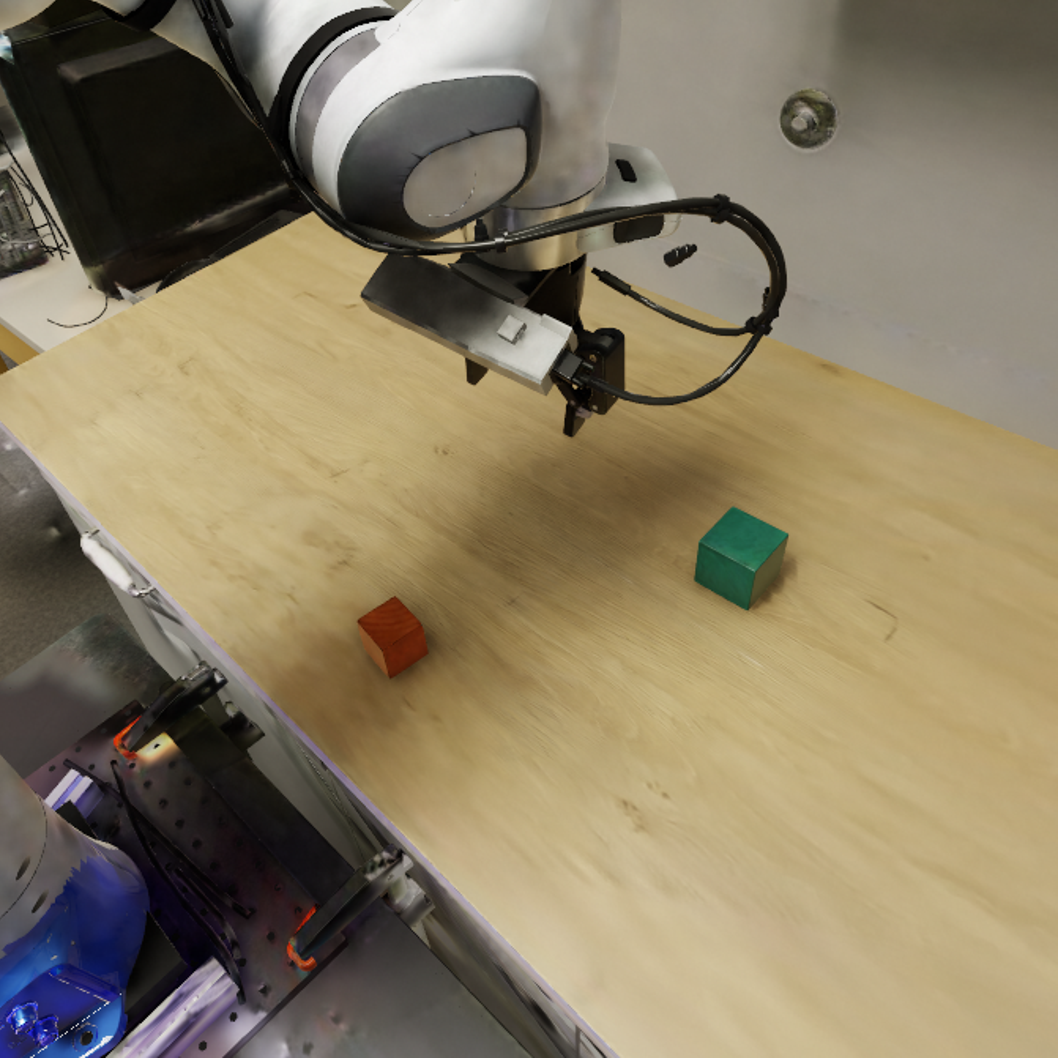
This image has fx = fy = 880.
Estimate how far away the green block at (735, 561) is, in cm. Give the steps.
Physical size ≈ 6.8 cm
Edge pixels: (718, 594), (759, 520)
Apparent size = √((759 - 718)² + (594 - 520)²) = 85 px
Depth = focal length · physical size / apparent size = 880 · 6.8 / 85 = 70.4 cm
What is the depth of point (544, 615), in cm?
73.1
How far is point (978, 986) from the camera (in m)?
0.508
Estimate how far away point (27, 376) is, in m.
1.084
